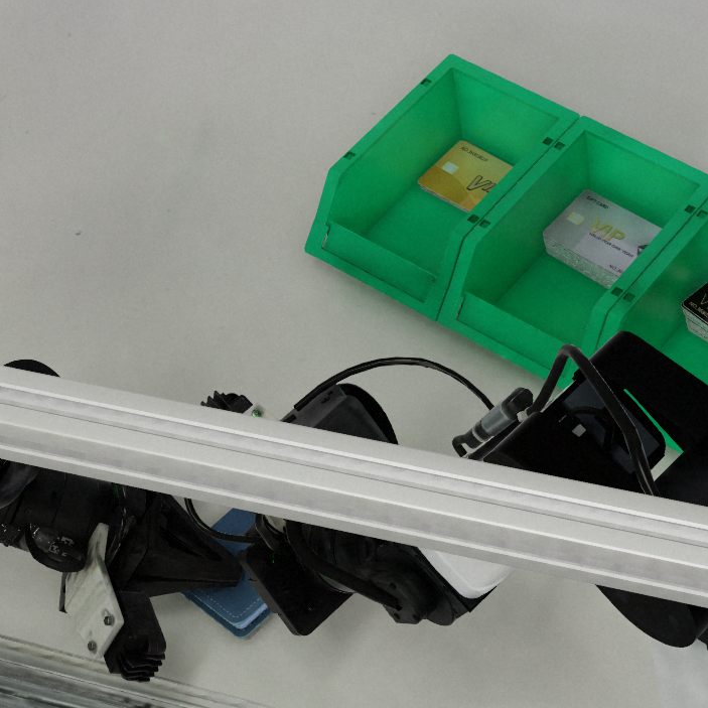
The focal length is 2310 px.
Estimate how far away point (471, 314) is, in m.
1.603
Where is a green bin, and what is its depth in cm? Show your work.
Location: (520, 301)
Edges: (488, 350), (643, 143)
Apparent span = √((643 - 488)² + (350 - 143)²) = 259 px
True span ≈ 18.7 cm
Distance from the camera = focal length · true span / apparent span = 2310 · 18.7 / 259 = 166.8 cm
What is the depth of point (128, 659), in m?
1.372
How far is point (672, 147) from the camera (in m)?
1.750
